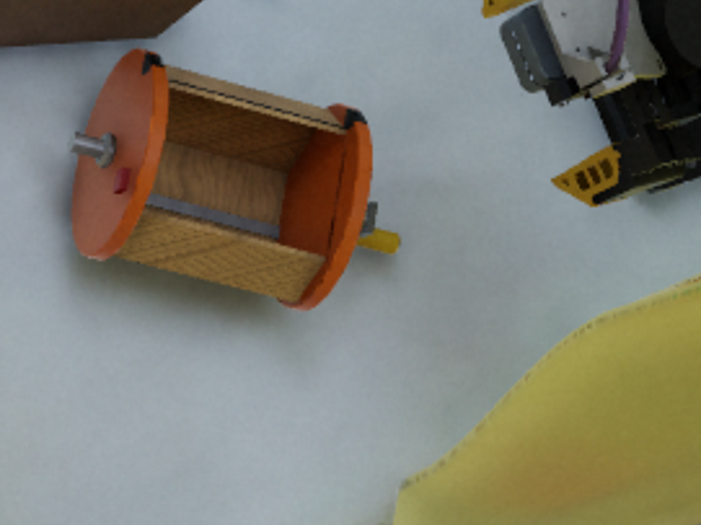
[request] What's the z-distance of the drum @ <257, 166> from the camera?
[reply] 2.25 meters
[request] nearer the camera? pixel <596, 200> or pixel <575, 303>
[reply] pixel <596, 200>
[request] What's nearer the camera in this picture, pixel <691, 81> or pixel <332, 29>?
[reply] pixel <691, 81>
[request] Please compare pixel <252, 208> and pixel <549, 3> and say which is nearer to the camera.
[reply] pixel <549, 3>
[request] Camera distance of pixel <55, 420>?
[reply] 2.17 meters
